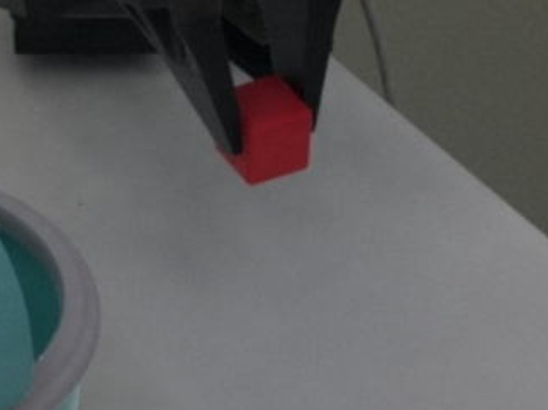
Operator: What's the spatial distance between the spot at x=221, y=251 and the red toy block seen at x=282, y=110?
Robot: Roughly 0.09 metres
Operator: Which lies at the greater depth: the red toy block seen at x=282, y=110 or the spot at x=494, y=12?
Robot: The spot at x=494, y=12
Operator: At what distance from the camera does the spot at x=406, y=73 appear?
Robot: Roughly 2.94 metres
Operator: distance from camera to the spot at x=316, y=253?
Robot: Roughly 1.57 metres
